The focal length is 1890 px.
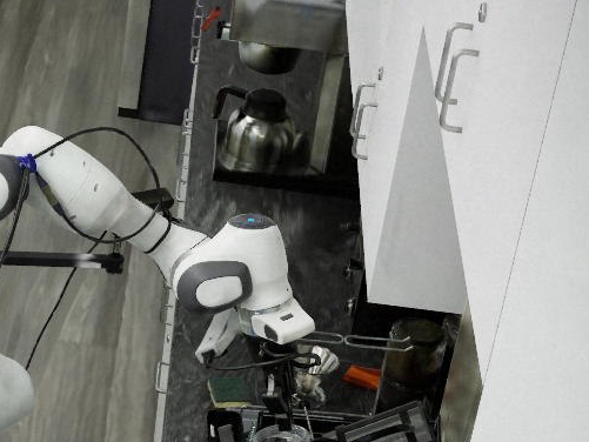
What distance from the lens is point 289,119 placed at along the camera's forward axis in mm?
4311

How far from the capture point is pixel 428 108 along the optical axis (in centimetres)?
284.0

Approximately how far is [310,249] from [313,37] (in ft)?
1.55

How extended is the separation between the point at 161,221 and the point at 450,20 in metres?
0.63

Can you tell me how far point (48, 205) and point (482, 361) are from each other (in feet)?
3.13

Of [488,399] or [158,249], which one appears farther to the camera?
[158,249]

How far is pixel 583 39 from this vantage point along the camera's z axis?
167.5cm

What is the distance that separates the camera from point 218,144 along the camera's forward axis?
4.36 metres

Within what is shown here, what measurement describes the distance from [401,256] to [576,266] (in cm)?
138.0

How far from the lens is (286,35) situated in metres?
4.14

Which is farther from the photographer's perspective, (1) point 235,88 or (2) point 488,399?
(1) point 235,88

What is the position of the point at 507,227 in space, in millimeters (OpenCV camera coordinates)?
(216, 7, 1912)

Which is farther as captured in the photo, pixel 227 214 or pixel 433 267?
pixel 227 214

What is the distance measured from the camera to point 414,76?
2815 mm

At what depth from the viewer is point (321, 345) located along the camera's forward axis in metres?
3.74

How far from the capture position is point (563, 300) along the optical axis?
1.62 m

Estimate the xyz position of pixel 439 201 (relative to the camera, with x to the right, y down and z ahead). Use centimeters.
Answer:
(22.4, -3.0, 291.7)
